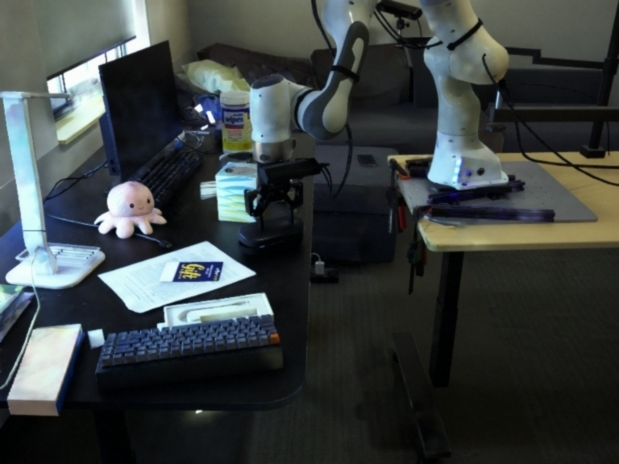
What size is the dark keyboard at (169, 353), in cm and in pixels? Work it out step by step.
True size ~ 30.4 cm
Endpoints: (98, 363), (279, 340)
Size in the image = sqrt((279 - 98)**2 + (363 - 340)**2) = 182 px
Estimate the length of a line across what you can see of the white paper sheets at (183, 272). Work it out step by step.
True size ~ 27.7 cm
Endpoints: (116, 294), (232, 258)
Size in the image = sqrt((232 - 116)**2 + (294 - 258)**2) = 121 px
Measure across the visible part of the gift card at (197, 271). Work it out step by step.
True size ~ 13.3 cm
Endpoints: (162, 271), (221, 271)
Size in the image = 221 - 162 = 59 px
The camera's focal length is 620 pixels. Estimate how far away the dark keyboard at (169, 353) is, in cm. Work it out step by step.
Distance from the camera = focal length * true size / size in the image = 620 * 30.4 / 182 = 103.6 cm
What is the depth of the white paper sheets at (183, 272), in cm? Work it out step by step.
Distance from the camera = focal length * true size / size in the image = 620 * 27.7 / 121 = 141.9 cm
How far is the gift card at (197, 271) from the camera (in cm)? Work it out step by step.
Distance from the camera = focal length * true size / size in the image = 620 * 13.3 / 59 = 139.8 cm
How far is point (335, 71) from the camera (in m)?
1.30
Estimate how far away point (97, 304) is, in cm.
127.8
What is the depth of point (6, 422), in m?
1.84
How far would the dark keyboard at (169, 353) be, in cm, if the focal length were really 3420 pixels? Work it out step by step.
Distance from the camera = focal length * true size / size in the image = 3420 * 30.4 / 182 = 571.3 cm
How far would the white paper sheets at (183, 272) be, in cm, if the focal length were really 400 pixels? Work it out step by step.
Distance from the camera = focal length * true size / size in the image = 400 * 27.7 / 121 = 91.6 cm
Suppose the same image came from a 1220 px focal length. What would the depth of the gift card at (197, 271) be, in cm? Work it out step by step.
Distance from the camera = focal length * true size / size in the image = 1220 * 13.3 / 59 = 275.0 cm
